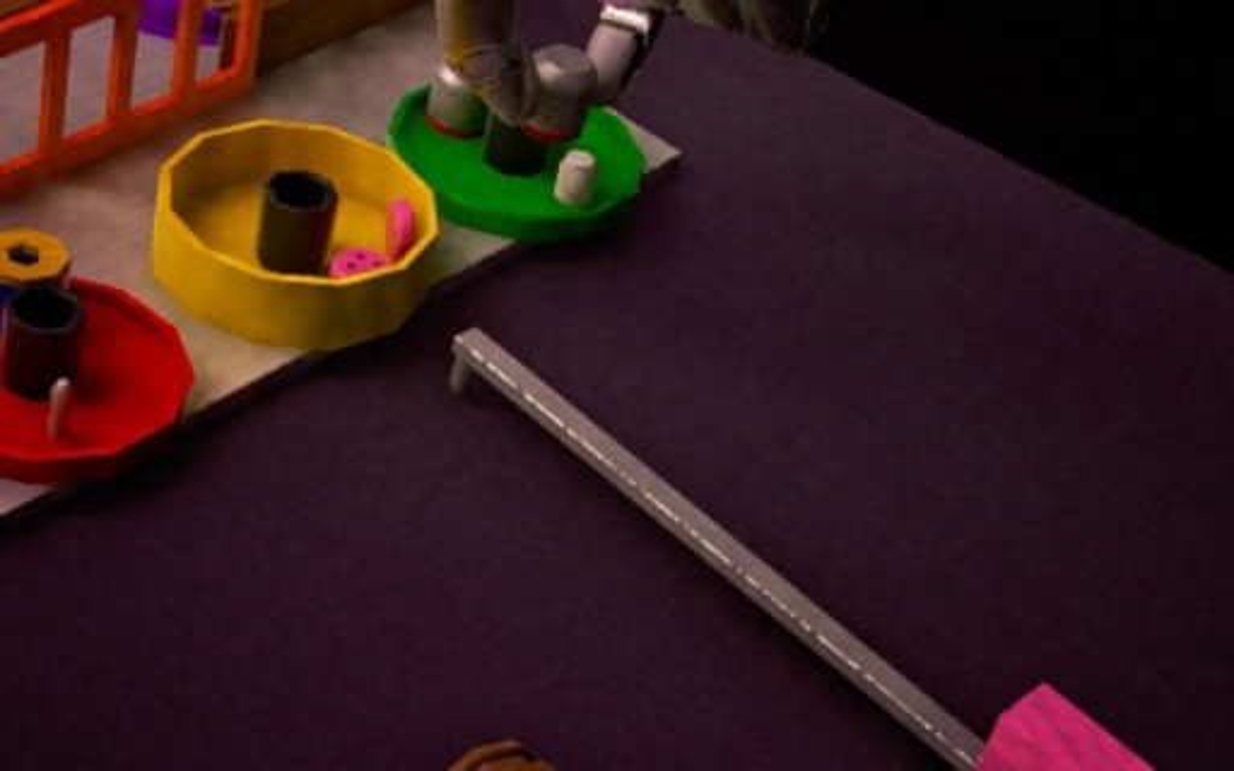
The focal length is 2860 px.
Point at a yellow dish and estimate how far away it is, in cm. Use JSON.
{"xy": [280, 189], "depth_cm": 77.1}
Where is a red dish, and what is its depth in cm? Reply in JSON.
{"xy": [100, 389], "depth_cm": 71.9}
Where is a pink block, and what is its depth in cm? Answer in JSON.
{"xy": [1059, 740], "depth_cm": 65.2}
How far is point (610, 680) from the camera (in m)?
0.69
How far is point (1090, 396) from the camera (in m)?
0.81
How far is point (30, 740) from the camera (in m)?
0.64
